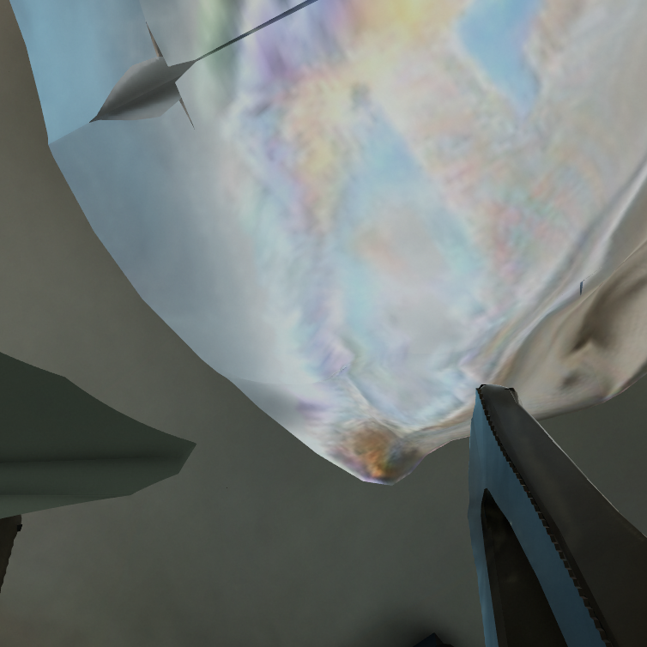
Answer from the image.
**Am I right that the surface at (456, 464) is closer to the camera than the surface at (643, 98), or not?**
no

**Guess how far the surface at (267, 184) is from the lens. [mm]**
188 mm

**Depth reading at the surface at (100, 208)? [mm]**
246 mm

**Give me the range from the camera to the surface at (438, 113). [mm]**
177 mm

**Who is nearer to the camera, the surface at (643, 423) or the surface at (637, 11)?**
the surface at (637, 11)

**How far apart, point to point, are the surface at (456, 464) and the surface at (643, 423)? [mm]**
112 mm

